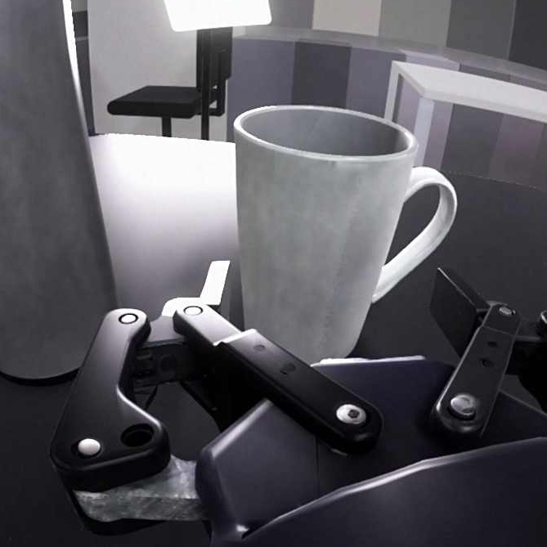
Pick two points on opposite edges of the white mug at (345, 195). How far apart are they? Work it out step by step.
Real size: about 13.2 cm
Edges: (342, 108), (352, 348)
Apparent size = sqrt((352 - 342)^2 + (348 - 108)^2) = 240 px
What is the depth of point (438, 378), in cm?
8.8
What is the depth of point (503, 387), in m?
0.195
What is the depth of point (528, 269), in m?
0.303
